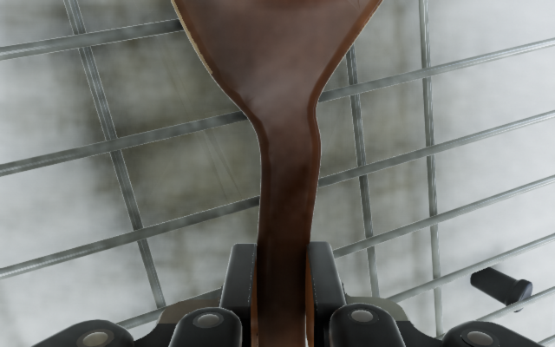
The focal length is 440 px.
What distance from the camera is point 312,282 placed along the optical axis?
3.79 inches

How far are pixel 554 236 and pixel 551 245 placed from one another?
0.05 m

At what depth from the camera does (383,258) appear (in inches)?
7.54

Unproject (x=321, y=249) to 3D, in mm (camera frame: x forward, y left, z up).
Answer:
(114, -11, -20)

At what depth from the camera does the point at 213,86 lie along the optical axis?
149mm

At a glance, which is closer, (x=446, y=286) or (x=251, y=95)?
(x=251, y=95)

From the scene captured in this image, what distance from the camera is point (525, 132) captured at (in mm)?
199

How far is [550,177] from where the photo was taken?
17.1 cm

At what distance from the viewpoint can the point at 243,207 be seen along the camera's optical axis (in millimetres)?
130

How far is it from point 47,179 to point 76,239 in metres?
0.02

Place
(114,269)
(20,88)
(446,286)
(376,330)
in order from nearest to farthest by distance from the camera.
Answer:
(376,330)
(20,88)
(114,269)
(446,286)

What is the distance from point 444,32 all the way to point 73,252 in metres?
0.15

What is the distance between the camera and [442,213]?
158mm

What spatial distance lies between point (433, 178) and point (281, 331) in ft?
0.25

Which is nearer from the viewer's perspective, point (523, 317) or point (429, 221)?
point (429, 221)

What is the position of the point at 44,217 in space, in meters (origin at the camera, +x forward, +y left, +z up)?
(0.142, 0.076, -0.014)

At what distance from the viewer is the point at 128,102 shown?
0.14 meters
